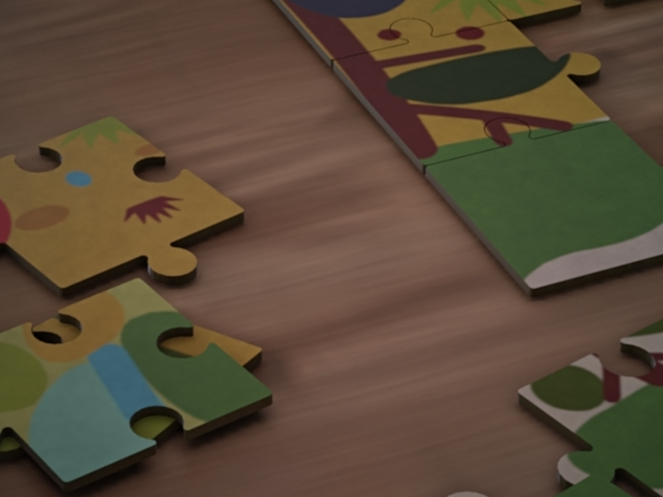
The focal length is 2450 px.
Where along the depth axis is the spot at (625, 124), counting from the camera (centimeters)? Roughly is fine. Number only.
61
What's the range from the camera to the spot at (454, 356) (centimeters)? Roughly is fine. Number only.
53
How far from the camera would you say the spot at (108, 264) is (centimeters)? Roughly is fine. Number only.
56
How far off is the spot at (407, 306) from whoever took this picture (centimeters)? Roughly is fine. Number only.
55
How much distance separates the camera from the spot at (498, 289) (centimeters)? Roughly is fine. Number only.
55
